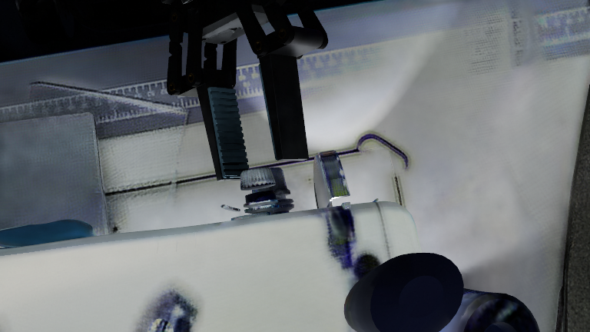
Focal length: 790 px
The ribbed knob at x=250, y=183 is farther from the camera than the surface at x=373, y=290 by 145 millimetres.
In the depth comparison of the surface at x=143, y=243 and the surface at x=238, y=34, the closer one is the surface at x=143, y=243.
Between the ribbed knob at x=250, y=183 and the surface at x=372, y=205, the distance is 61 millimetres.
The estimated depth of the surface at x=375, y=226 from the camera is 378 millimetres.
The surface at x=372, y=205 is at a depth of 386 millimetres.
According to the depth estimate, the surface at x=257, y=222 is 379 millimetres from the camera.
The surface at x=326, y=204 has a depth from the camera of 403 millimetres.
